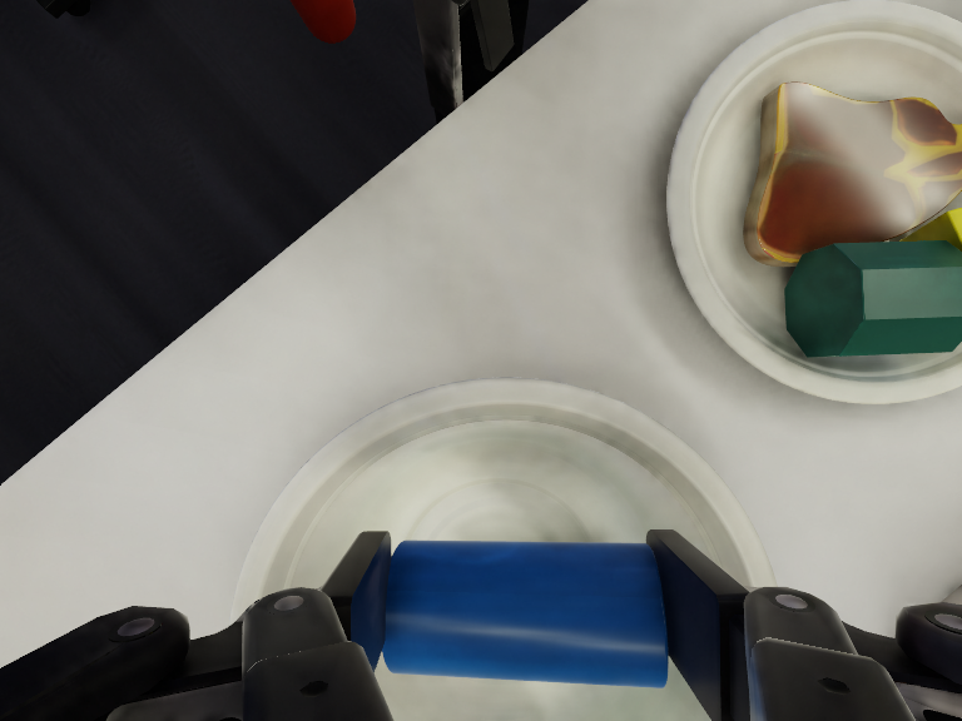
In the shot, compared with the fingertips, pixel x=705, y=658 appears lower.
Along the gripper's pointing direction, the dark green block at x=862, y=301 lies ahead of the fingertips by 35 mm.
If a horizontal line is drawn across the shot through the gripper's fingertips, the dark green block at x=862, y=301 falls above it.
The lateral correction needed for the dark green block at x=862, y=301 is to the right.
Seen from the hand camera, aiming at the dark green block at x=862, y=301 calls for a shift up.
